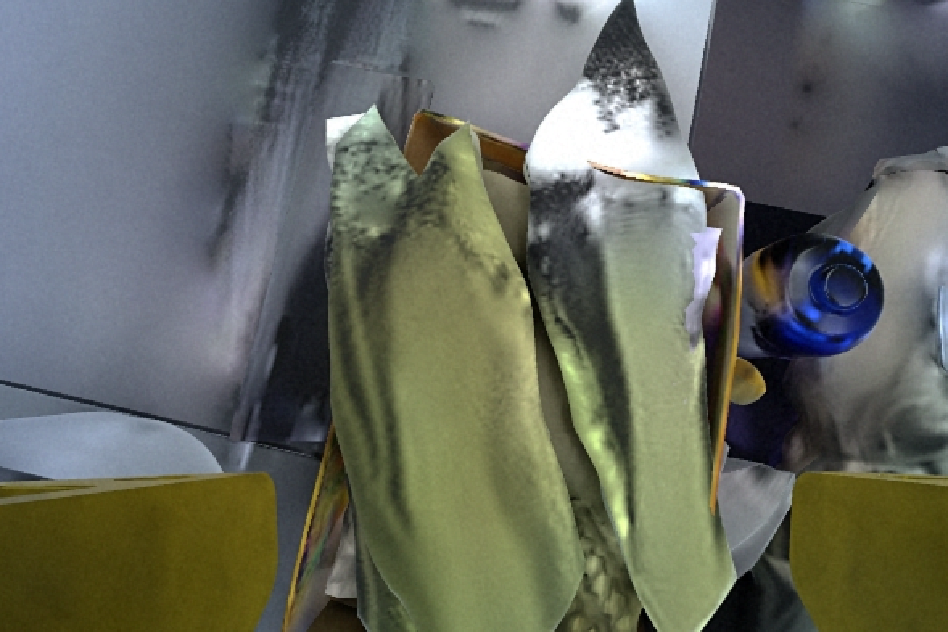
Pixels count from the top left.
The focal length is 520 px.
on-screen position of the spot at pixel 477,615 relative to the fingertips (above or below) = below
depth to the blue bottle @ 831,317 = 27.5 centimeters
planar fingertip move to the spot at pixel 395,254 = 3.6 centimeters to the left, 3.1 centimeters up
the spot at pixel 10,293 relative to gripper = 21.0 centimeters to the left, 1.4 centimeters up, 15.2 centimeters forward
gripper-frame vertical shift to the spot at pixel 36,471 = 2.6 centimeters down
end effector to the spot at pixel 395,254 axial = 8.8 centimeters
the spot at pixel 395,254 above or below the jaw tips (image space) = above
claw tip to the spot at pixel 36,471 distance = 15.1 centimeters
